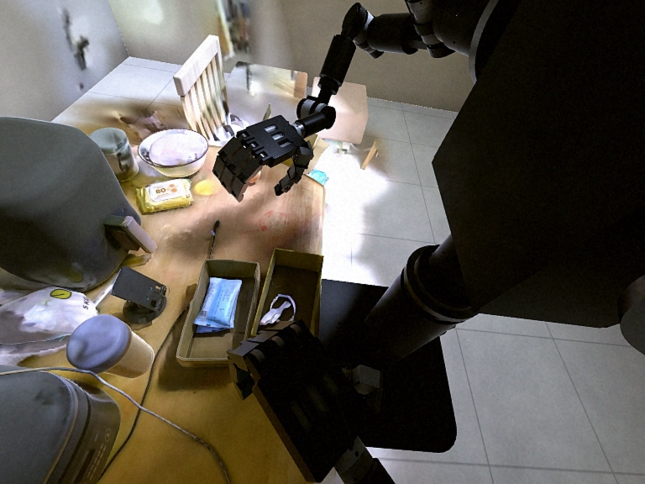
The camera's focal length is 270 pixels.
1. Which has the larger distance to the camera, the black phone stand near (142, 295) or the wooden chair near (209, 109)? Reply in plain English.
I'd go with the wooden chair.
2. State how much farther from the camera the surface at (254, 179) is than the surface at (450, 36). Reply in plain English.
The surface at (254, 179) sits 44.6 cm further back.
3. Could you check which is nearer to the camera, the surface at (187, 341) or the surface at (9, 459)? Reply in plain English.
It looks like the surface at (9, 459) is nearer.
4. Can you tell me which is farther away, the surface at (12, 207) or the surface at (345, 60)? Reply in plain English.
Probably the surface at (345, 60).
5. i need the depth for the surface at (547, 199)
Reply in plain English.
It's roughly 23.9 cm from the lens.
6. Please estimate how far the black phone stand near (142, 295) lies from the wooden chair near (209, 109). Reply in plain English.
My estimate is 86.4 cm.
